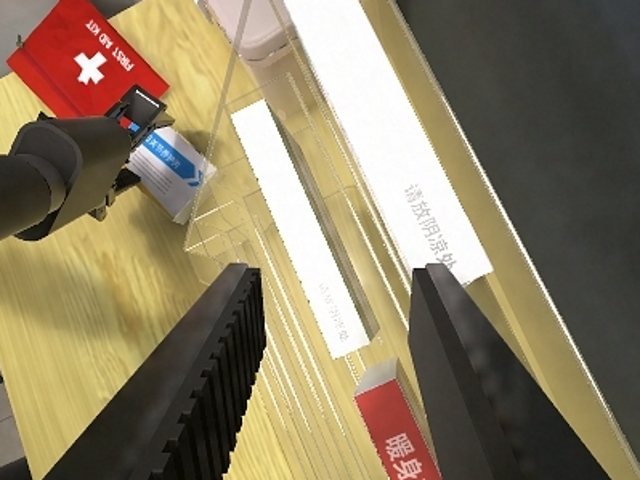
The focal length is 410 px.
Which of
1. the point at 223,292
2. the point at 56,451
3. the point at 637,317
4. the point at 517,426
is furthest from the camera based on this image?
the point at 56,451

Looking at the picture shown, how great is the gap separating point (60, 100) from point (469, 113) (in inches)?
20.00

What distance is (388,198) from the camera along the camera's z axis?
0.416ft

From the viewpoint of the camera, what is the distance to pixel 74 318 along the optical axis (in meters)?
0.523

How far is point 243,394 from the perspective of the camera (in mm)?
76

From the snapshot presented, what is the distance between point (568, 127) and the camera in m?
0.227

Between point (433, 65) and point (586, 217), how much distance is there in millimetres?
264

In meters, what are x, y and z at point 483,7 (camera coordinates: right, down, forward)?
(0.113, -0.158, 0.280)

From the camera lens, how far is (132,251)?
521 millimetres

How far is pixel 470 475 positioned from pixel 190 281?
486 mm

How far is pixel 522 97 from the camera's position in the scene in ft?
0.908

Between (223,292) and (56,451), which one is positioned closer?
(223,292)

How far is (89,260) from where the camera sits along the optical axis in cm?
53.0

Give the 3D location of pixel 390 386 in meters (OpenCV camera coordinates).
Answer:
(0.034, 0.068, 0.187)

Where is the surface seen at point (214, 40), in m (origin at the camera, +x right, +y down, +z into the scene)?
(-0.131, -0.250, 0.538)

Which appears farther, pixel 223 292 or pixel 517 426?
pixel 223 292

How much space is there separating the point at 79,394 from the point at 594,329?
557mm

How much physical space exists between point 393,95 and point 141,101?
1.082 feet

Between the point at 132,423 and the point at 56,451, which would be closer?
the point at 132,423

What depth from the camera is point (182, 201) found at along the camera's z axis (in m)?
0.488

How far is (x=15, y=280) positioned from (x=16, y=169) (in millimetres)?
357

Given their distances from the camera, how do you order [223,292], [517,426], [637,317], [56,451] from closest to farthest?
1. [517,426]
2. [223,292]
3. [637,317]
4. [56,451]

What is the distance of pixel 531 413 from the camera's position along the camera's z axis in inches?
1.82
